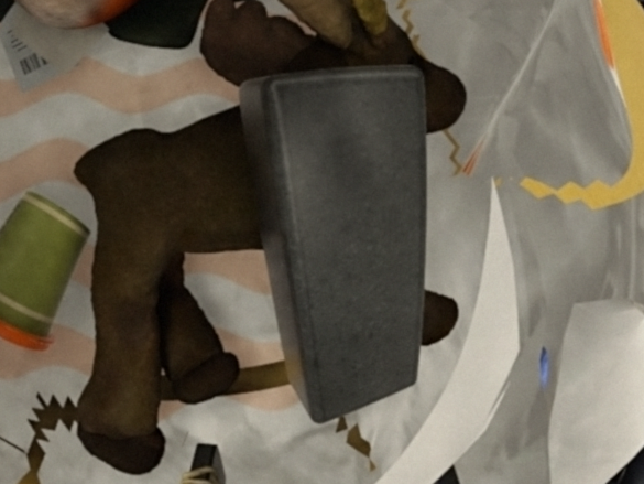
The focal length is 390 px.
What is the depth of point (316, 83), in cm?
8.8
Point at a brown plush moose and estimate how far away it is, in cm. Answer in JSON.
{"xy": [170, 206], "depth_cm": 12.0}
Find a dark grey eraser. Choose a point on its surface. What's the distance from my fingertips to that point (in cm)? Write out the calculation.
Where the fingertips would meet: at (321, 448), depth ~ 12.8 cm
Dark grey eraser: at (369, 264), depth ~ 12.0 cm
Ahead = object depth - fingertip depth = 12.0 - 12.8 = -0.8 cm
Right of the fingertips ~ 1.4 cm
Down from the fingertips ~ -6.3 cm
Straight-line distance = sqrt(ahead**2 + right**2 + down**2) = sqrt((-0.8)**2 + 1.4**2 + (-6.3)**2) = 6.5 cm
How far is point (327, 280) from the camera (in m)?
0.117
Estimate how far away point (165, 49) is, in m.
0.164
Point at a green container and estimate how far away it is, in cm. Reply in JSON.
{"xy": [29, 289], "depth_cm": 12.3}
